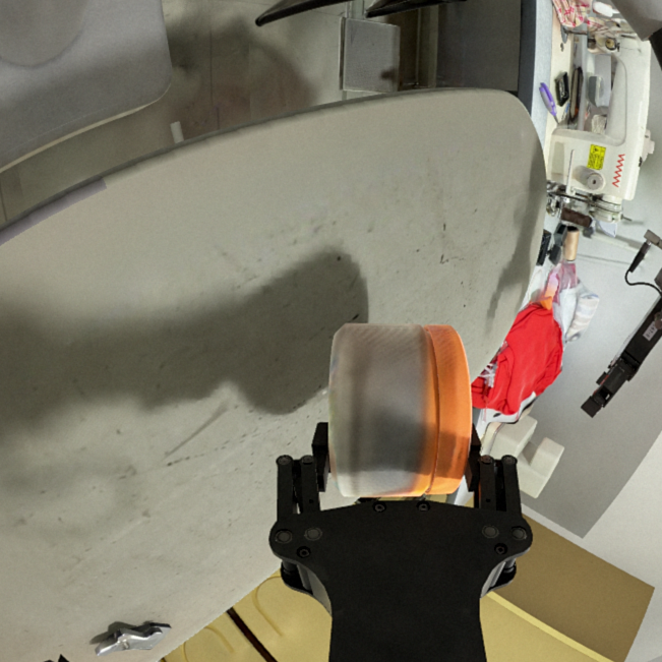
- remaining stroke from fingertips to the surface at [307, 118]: 5.7 centimetres.
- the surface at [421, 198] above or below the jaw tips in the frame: Above.
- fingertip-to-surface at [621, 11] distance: 38.4 centimetres.
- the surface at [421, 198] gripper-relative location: Right 2.2 centimetres; up 10.0 centimetres; forward 13.7 centimetres.
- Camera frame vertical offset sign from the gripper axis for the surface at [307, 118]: Up.
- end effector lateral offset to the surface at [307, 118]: Left 4.5 centimetres.
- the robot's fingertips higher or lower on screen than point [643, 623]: Higher.
